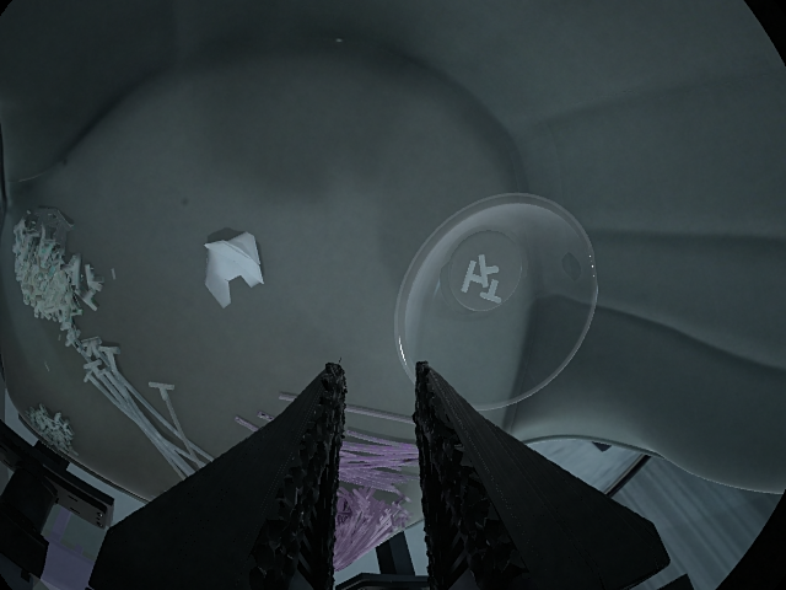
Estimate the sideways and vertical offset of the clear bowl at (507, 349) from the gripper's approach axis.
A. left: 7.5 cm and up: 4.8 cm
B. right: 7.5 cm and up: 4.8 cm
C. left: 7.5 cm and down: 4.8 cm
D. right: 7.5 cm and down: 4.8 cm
D. right: 7.5 cm and down: 4.8 cm

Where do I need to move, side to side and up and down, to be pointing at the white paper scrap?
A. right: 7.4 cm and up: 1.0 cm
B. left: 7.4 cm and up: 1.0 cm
B. left: 7.4 cm and up: 1.0 cm

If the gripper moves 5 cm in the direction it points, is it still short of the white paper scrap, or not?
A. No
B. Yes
B. Yes

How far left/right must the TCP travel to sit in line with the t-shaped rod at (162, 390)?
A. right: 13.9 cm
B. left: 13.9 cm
B. left: 13.9 cm

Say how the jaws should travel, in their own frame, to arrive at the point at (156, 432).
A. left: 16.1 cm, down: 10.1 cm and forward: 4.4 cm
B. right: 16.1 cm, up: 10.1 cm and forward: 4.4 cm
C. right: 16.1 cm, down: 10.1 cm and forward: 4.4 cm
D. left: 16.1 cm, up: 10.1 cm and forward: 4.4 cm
A. left: 16.1 cm, down: 10.1 cm and forward: 4.4 cm

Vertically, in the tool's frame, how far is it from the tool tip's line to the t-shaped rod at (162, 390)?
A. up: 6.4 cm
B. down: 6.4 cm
B. down: 6.4 cm

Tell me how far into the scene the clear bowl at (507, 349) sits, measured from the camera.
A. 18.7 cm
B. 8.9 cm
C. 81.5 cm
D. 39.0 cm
A. 18.7 cm

